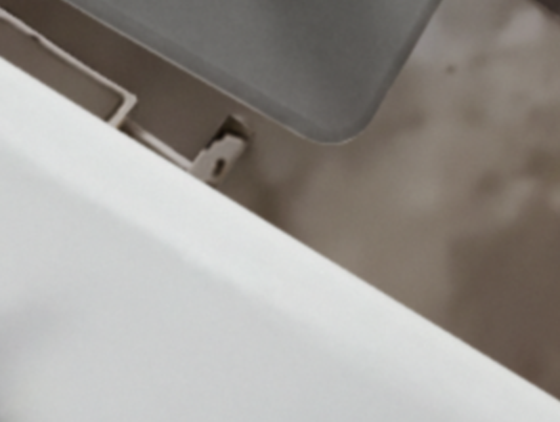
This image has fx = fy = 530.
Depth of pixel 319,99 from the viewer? 0.638 m
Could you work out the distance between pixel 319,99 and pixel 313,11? 0.103 m
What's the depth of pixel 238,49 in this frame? 0.626 m
